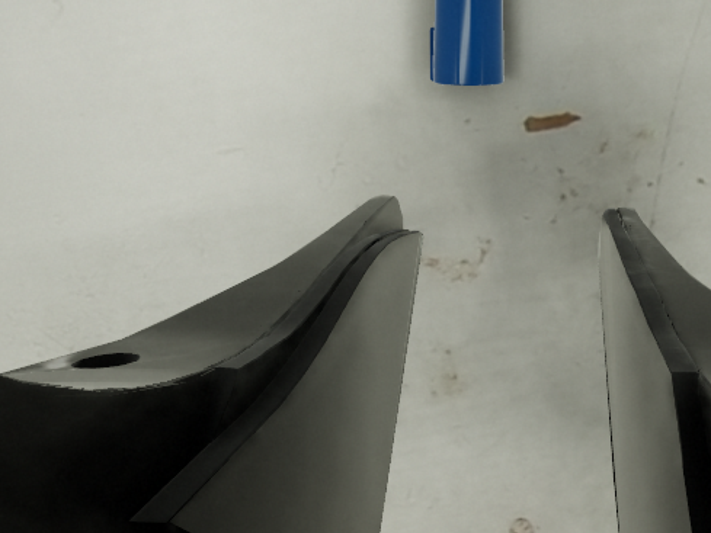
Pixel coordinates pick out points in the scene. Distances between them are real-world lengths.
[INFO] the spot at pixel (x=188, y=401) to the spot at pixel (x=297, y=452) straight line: 2 cm
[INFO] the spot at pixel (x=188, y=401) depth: 7 cm
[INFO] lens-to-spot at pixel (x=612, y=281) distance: 12 cm
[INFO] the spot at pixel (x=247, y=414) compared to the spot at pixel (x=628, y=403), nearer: the spot at pixel (x=247, y=414)
